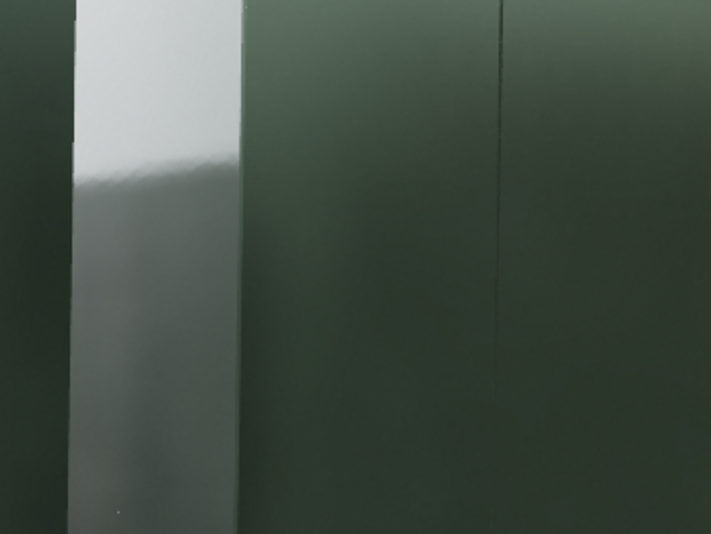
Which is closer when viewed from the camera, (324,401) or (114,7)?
(324,401)

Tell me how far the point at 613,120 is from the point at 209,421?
605 mm

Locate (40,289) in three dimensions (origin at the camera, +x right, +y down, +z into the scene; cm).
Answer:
(-30.5, 2.2, 229.8)

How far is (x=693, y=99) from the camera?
9.062 ft

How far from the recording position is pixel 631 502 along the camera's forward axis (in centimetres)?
269.7

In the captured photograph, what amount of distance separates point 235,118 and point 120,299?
0.318 meters

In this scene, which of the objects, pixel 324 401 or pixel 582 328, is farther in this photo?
pixel 582 328

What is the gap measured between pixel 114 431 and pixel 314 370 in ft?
0.981

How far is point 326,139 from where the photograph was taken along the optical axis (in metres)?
2.493

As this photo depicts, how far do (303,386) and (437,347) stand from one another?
0.176m

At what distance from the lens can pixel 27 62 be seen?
7.547 ft

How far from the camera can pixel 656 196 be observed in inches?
107.48

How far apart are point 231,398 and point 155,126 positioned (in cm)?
34.8

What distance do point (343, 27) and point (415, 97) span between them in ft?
0.376

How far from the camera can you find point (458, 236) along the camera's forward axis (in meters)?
2.580

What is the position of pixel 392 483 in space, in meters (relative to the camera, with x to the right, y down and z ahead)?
(0.040, 0.233, 2.523)

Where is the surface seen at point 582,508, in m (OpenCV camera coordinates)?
(0.258, 0.275, 2.658)

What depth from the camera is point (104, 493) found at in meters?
2.669

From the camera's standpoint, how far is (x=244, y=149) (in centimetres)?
243.9

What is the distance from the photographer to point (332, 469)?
2.484 m
